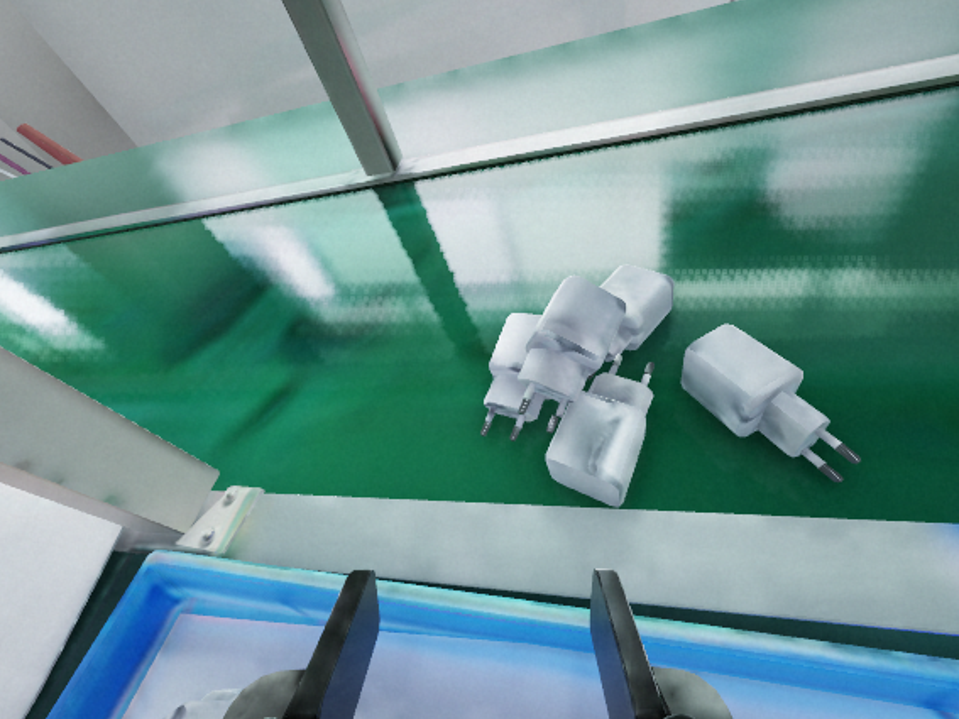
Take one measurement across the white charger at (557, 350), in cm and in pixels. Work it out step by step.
Real size ≈ 3.9 cm
Opposite edges: (531, 336), (595, 371)
Apparent size = √((595 - 531)² + (371 - 336)²) = 73 px
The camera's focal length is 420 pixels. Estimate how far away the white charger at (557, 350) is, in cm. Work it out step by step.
Depth = focal length · real size / apparent size = 420 · 3.9 / 73 = 22.4 cm
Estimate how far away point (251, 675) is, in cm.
18.8
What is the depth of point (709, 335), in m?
0.213
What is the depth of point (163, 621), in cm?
21.0
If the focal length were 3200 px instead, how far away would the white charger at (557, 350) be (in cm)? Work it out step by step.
Depth = focal length · real size / apparent size = 3200 · 3.9 / 73 = 171.0 cm
